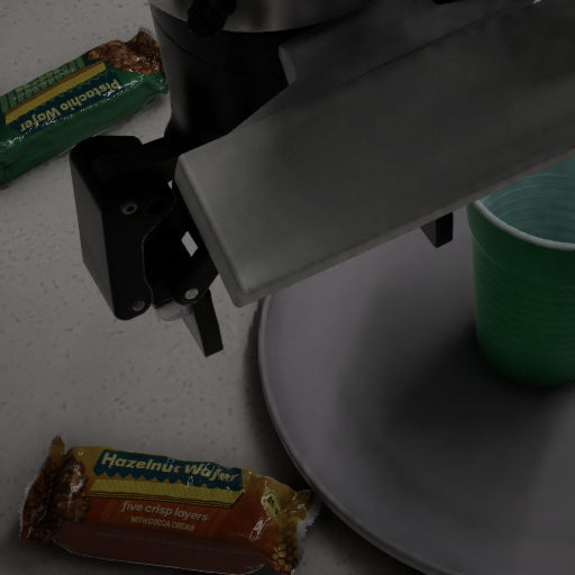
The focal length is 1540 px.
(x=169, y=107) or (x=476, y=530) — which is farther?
(x=169, y=107)

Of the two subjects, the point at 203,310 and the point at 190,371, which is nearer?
the point at 203,310

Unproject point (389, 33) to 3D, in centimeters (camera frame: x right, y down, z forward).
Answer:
(2.5, -6.3, 38.2)

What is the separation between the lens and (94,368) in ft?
2.39

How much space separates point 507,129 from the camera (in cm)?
37.2

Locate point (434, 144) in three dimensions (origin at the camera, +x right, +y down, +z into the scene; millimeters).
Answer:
(35, -34, 369)

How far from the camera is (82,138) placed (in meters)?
0.82

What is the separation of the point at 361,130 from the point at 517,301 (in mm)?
304

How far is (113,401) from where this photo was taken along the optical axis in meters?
0.72

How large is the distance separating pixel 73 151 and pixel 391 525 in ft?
0.88

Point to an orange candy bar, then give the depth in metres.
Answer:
(129, 493), 0.654 metres

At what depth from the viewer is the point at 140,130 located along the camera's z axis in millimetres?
828

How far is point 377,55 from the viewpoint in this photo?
377mm

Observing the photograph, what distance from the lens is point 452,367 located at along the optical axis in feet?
2.36

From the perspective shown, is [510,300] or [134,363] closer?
[510,300]

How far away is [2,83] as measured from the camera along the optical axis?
853 mm

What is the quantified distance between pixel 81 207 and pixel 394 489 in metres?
0.26
